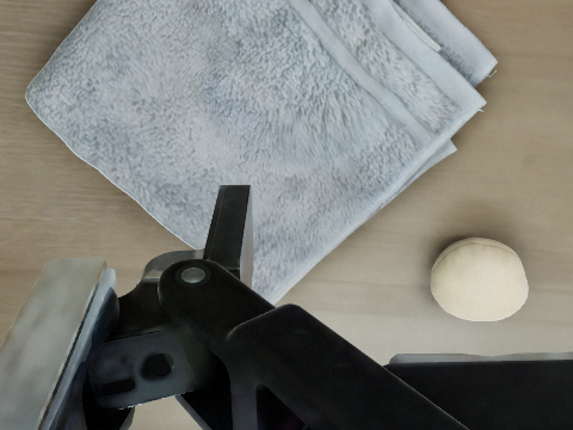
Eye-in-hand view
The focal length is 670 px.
Identify the one closer to the camera: the surface at <386, 379> or the surface at <30, 5>.
The surface at <386, 379>.

What's the camera depth reading for the surface at <564, 422>? Round it.
0.09 metres.

how far away is the surface at <564, 422> from the surface at <536, 208>
Round it.
0.31 metres.

So how far away from us is the surface at <536, 208> in this picture? Round it.
0.38 metres.

